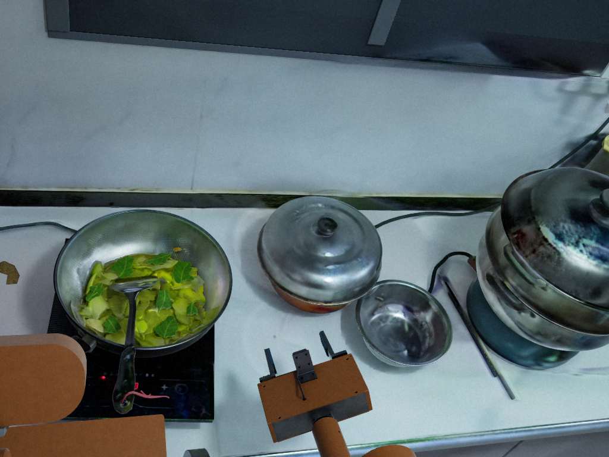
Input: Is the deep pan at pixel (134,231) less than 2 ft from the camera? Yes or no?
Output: No.
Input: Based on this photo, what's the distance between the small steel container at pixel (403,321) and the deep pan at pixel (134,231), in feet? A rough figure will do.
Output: Close to 2 ft.
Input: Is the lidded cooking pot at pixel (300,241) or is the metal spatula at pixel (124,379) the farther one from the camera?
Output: The lidded cooking pot is farther.
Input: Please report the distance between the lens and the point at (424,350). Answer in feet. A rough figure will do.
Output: That's 4 ft.
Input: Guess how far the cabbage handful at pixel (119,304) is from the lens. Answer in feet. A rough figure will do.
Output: 4 ft from the camera.
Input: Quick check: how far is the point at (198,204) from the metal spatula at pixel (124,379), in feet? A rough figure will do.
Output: Close to 2 ft.
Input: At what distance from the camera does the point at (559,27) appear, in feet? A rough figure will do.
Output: 4 ft from the camera.
